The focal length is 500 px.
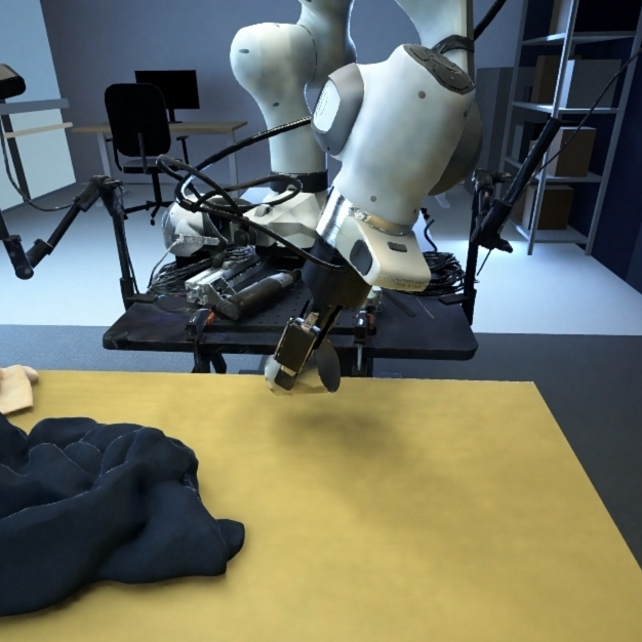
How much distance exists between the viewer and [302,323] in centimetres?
49.2

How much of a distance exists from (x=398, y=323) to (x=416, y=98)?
1.614 feet

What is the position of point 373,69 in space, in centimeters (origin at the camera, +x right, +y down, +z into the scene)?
(4.8, -22.8, 45.6)

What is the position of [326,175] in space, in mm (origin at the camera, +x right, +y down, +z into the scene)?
(11, -283, 980)

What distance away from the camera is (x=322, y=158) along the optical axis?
96.0 centimetres

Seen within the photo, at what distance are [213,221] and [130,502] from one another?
0.717 meters

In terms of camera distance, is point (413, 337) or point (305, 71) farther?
point (305, 71)

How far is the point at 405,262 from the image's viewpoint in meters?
0.442

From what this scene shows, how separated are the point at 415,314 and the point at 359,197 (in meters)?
0.467

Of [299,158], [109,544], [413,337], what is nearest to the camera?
[109,544]

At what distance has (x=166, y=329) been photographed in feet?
2.750

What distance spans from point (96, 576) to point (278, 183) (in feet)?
2.411

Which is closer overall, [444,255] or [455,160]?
[455,160]

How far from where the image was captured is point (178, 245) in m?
0.951

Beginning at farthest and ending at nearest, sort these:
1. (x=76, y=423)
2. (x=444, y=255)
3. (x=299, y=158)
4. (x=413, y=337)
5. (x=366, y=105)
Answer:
1. (x=444, y=255)
2. (x=299, y=158)
3. (x=413, y=337)
4. (x=76, y=423)
5. (x=366, y=105)

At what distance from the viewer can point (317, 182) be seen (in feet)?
3.155

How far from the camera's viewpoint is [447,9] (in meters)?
0.535

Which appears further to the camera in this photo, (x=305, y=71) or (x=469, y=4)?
(x=305, y=71)

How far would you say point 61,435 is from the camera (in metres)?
0.477

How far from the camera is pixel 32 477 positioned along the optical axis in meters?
0.420

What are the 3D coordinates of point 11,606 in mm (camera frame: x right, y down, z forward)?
(-235, 217, 384)

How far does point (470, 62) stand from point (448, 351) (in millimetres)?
399

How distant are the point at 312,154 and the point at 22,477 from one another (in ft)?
2.361
